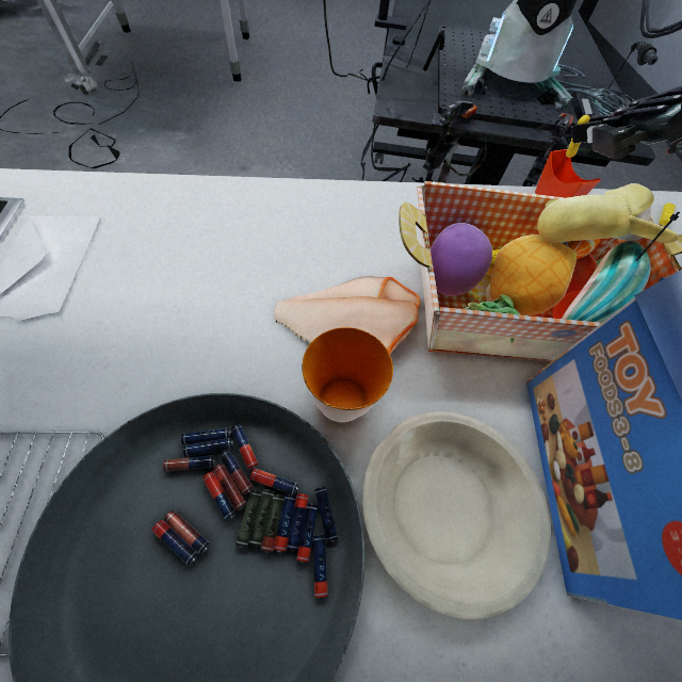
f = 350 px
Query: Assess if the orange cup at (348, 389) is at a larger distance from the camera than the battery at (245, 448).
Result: Yes
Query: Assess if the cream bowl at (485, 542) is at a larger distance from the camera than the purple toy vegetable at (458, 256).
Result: No
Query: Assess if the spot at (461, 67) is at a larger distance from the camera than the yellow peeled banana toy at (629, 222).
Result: Yes
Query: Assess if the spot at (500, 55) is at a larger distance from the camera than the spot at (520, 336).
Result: Yes
